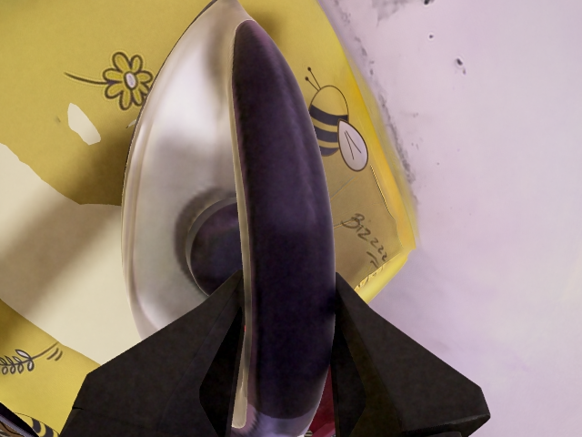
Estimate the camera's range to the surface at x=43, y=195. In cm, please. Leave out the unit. 17.6
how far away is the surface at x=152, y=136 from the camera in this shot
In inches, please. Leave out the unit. 5.4
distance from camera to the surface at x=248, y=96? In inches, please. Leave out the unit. 3.8
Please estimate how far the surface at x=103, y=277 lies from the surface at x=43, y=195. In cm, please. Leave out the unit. 8.2
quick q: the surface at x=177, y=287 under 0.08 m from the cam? Nope.
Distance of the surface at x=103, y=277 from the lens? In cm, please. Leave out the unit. 21.0
